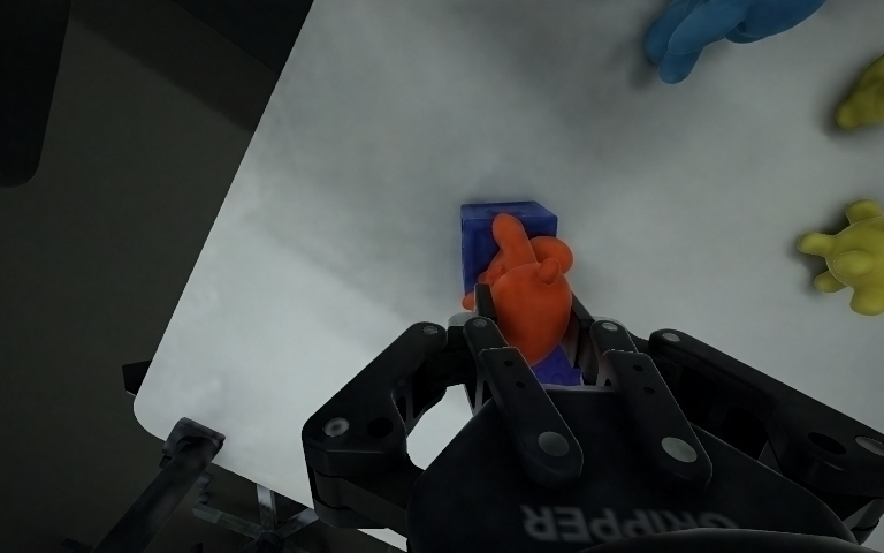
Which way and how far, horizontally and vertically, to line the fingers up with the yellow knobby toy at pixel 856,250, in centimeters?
22.3 cm right; 0.9 cm up.

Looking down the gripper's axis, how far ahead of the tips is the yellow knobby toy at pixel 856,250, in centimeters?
About 6.1 cm.

